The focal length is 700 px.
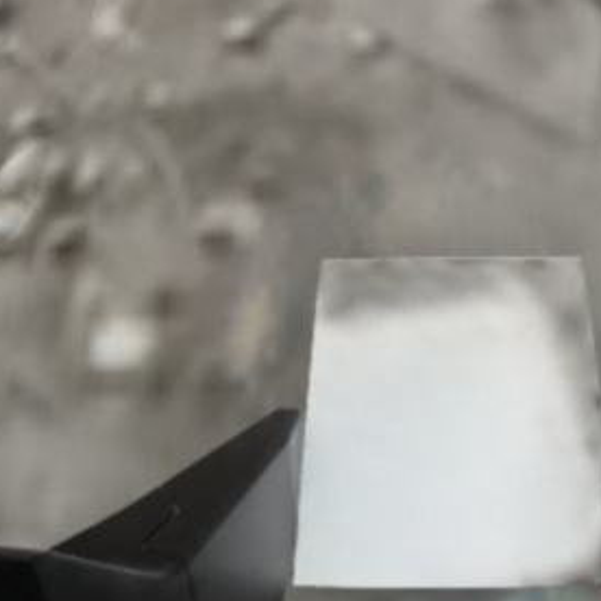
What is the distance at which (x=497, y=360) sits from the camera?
0.106m

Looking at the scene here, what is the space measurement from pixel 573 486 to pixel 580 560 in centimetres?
1.1

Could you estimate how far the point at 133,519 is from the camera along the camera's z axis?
0.070 m

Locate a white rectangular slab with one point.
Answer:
(467,386)

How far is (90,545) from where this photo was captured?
0.209ft

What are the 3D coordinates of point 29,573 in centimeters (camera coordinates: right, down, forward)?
(-1.7, 1.6, 3.8)

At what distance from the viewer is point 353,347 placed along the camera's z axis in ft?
0.357

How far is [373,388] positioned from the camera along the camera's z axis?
0.106 m

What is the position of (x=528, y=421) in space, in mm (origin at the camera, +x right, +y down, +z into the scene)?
(35, 18, 102)

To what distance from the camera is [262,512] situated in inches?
3.27

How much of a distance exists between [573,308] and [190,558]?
77mm

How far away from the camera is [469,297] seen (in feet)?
0.363

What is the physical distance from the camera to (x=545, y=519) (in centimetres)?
9.6

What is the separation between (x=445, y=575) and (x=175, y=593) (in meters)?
0.052
